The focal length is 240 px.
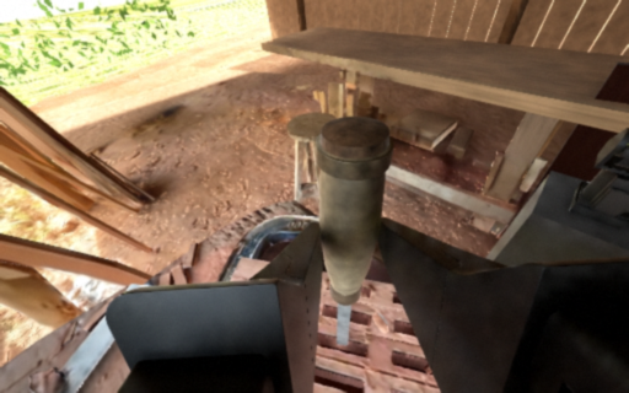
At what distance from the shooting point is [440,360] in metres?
0.068

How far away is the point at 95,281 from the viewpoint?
43.76 inches

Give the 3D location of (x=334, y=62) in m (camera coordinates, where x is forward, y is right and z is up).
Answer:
(1.285, 0.108, 0.718)

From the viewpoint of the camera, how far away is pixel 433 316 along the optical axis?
2.71 inches

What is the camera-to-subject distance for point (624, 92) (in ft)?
2.217

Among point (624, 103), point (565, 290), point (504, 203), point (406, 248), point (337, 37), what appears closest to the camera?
point (565, 290)

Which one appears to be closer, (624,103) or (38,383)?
(38,383)

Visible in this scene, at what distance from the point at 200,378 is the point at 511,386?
0.189 ft

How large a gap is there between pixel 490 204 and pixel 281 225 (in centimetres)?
107.4

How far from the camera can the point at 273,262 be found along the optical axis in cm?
7.1

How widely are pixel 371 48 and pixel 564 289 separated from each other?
1.555 metres

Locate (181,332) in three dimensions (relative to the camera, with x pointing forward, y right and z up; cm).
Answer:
(4.0, -2.2, -2.3)

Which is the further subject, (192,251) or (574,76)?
(574,76)

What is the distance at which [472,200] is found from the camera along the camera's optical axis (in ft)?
3.643

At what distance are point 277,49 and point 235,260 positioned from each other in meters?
1.630

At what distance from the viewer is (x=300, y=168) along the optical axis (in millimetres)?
1182

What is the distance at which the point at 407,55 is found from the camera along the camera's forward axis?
1.175 meters
